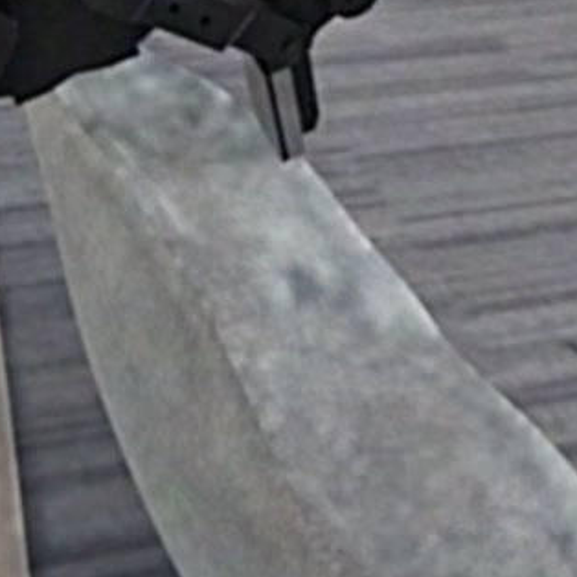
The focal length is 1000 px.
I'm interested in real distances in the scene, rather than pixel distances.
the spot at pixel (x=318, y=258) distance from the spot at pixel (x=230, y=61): 79.8 cm.
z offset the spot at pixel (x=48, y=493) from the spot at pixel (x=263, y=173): 28.1 cm.
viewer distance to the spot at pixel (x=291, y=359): 28.3 cm.
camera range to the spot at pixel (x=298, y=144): 27.0 cm.
